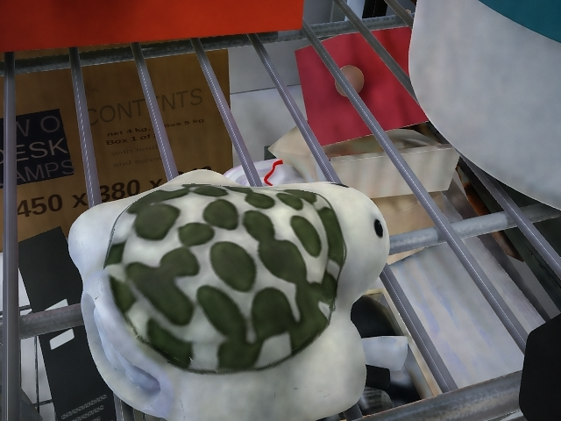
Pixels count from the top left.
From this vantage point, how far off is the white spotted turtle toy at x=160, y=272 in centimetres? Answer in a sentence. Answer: The depth is 9.8 cm.
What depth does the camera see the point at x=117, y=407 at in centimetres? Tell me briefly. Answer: 10.8 cm from the camera.
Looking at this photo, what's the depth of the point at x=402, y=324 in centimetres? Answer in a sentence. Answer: That's 55.3 cm.
